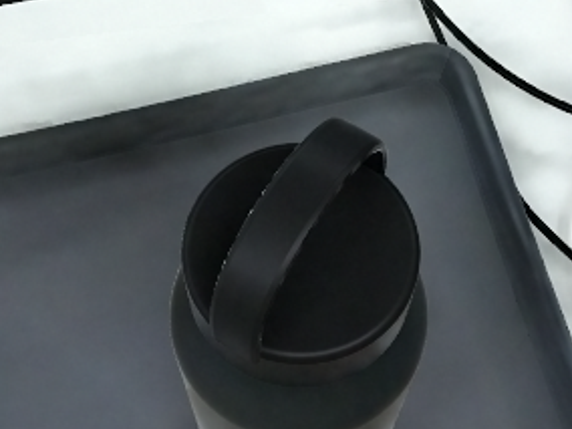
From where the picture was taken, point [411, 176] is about 0.537 m away.
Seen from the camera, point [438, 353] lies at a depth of 0.497 m.
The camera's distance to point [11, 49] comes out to 0.572 m.
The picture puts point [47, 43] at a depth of 0.574 m.
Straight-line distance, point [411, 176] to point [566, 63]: 0.113 m.
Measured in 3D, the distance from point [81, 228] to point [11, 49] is 0.118 m.
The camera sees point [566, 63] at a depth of 0.569 m.
